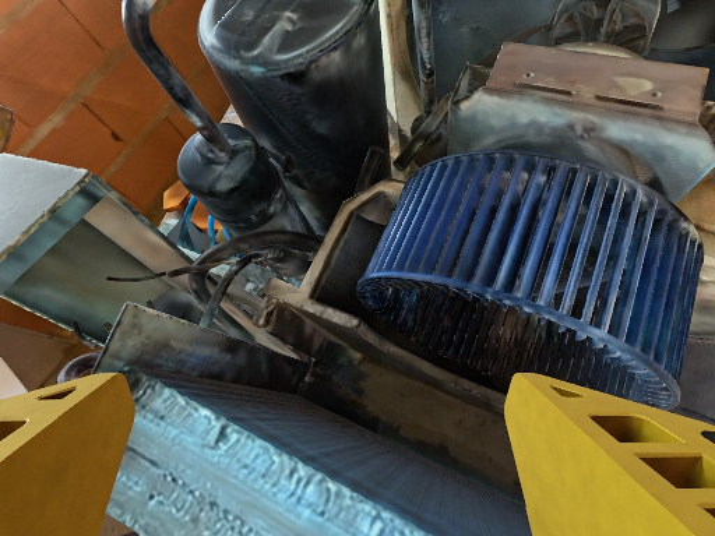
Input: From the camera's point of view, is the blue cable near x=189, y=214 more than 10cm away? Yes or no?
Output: yes
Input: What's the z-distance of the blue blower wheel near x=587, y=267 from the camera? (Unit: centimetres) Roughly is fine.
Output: I'd say 22cm.
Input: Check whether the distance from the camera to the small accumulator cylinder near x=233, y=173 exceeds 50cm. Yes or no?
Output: no
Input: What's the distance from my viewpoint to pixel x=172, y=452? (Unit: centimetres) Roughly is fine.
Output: Depth: 16cm.
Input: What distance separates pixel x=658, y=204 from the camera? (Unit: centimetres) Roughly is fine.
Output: It's roughly 18cm from the lens.
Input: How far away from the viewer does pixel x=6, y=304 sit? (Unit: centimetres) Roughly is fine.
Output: 119cm or so.
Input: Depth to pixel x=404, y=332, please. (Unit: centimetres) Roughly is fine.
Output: Roughly 30cm from the viewpoint.
